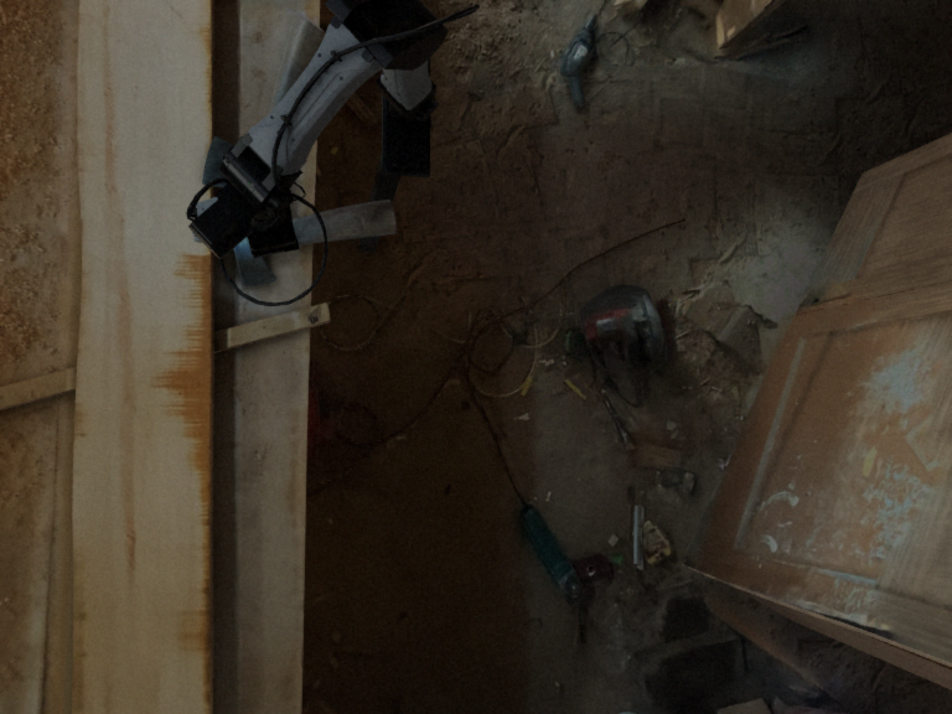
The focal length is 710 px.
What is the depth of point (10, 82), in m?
1.122
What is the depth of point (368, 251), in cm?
213.4
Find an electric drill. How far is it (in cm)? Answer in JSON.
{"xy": [578, 51], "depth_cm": 224.9}
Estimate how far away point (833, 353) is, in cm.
197.5
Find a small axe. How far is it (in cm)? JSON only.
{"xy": [339, 223], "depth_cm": 118.4}
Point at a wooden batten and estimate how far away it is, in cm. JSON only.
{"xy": [278, 329], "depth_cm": 116.1}
